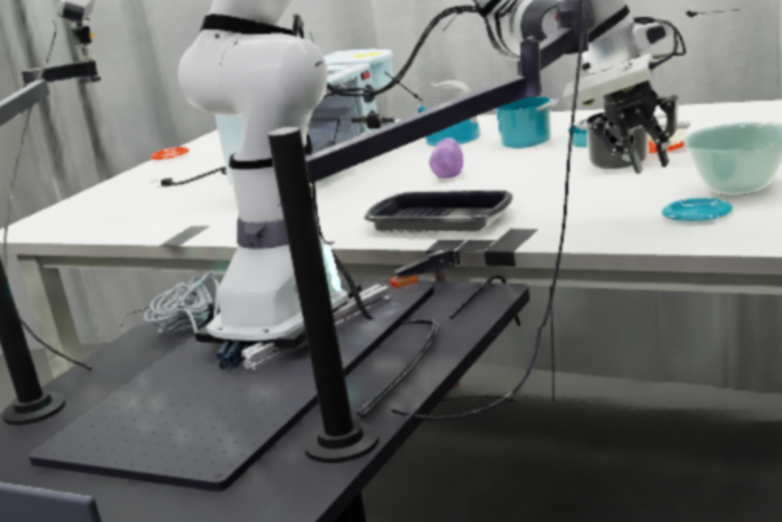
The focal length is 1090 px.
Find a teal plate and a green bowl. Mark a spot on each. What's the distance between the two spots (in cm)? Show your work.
Teal plate: pixel (708, 206), depth ~ 171.5 cm
Green bowl: pixel (725, 166), depth ~ 170.2 cm
Gap in the image plane ~ 6.5 cm
Depth gap = 171.5 - 170.2 = 1.3 cm
Distance = sqrt(gap in the image plane**2 + depth gap**2) = sqrt(6.5**2 + 1.3**2) = 6.6 cm
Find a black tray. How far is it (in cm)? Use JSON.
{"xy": [386, 211], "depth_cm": 194.5}
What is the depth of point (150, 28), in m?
3.230
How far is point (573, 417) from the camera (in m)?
2.775
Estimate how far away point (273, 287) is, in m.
1.513
